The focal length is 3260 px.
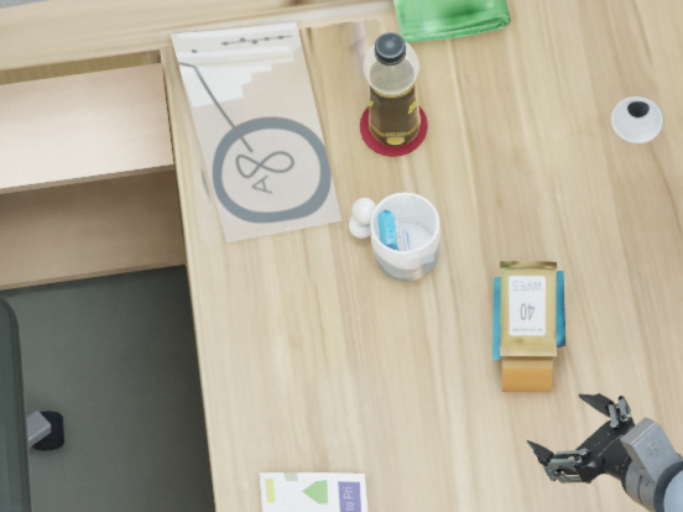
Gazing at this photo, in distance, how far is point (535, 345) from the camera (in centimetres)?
416.6

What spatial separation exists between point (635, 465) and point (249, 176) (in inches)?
33.99

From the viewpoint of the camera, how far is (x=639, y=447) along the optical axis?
370.0cm

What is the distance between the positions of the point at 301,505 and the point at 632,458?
0.609 meters

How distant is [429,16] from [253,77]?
0.256 m

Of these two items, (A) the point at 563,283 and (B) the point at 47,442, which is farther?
(B) the point at 47,442

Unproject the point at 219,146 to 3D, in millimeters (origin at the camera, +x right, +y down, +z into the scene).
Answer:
(-165, -148, 4417)

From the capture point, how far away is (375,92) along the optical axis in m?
4.287

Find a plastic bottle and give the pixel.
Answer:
(396,111)

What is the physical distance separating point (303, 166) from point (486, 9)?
1.101ft

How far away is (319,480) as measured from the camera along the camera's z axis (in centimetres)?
419.8

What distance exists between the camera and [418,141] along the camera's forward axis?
440.8 centimetres

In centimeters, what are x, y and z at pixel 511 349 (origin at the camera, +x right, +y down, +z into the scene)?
(21.8, 12.0, 417.1)

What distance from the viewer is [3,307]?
15.447ft

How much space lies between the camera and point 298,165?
14.442ft

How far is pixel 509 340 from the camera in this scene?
416.4cm

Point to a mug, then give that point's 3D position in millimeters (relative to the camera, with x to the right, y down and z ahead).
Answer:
(412, 217), at (95, -52, 4333)

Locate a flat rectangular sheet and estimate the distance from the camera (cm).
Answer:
(228,102), 444.7 cm
